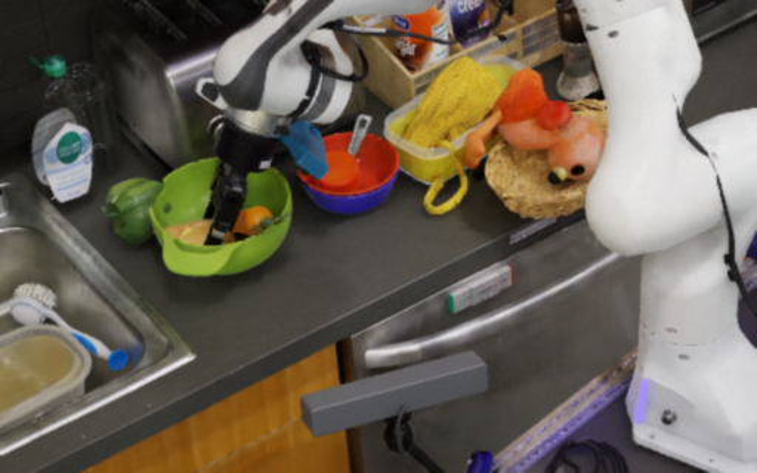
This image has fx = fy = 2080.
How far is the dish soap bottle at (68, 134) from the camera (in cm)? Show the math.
Real span ≈ 8.2 cm
Opposite edges: (31, 136), (91, 133)
Apparent span = √((91 − 31)² + (136 − 133)²) = 60 px
Depth = focal length × real span / apparent span = 2080 × 8.2 / 60 = 284.3 cm
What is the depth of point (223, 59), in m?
2.489
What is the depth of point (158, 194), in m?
2.755
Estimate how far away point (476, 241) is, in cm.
275.7
